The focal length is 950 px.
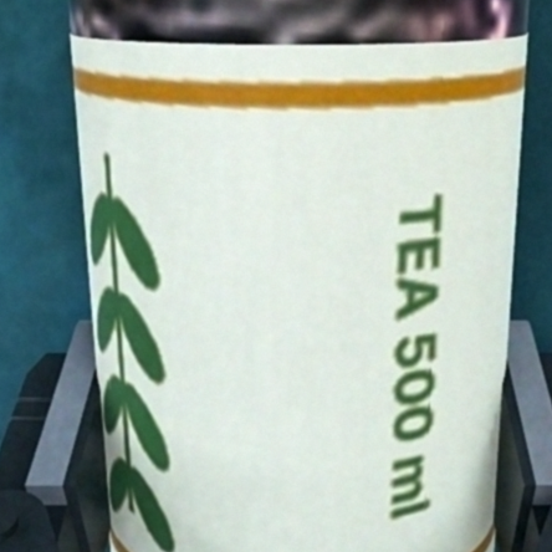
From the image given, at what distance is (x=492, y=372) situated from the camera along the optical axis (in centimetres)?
13.4

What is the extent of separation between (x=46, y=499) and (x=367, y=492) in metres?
0.043

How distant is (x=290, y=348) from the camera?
11.8 cm

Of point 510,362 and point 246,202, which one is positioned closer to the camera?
point 246,202

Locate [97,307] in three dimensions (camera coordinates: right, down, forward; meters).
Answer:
(-0.025, 0.005, 0.136)

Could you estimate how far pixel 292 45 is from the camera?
107 mm

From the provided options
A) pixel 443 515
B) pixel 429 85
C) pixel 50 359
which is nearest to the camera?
pixel 429 85

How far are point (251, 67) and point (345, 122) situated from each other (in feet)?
0.040

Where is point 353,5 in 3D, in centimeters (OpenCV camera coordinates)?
(0.9, -3.0, 10.6)

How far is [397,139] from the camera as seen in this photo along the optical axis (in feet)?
0.368

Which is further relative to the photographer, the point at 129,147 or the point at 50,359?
the point at 50,359

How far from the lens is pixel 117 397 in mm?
135

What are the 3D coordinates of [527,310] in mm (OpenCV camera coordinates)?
(47, 6, 174)

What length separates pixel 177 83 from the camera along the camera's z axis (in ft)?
0.368

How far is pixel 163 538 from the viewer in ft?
0.440

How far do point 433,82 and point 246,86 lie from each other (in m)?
0.022

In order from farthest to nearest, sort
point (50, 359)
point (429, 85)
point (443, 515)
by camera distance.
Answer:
point (50, 359) → point (443, 515) → point (429, 85)

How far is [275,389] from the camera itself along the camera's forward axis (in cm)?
12.0

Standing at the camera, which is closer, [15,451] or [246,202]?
[246,202]

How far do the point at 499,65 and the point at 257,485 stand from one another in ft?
0.204

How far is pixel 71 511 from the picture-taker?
0.131 metres

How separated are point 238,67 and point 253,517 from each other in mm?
58

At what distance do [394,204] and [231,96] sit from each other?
23mm
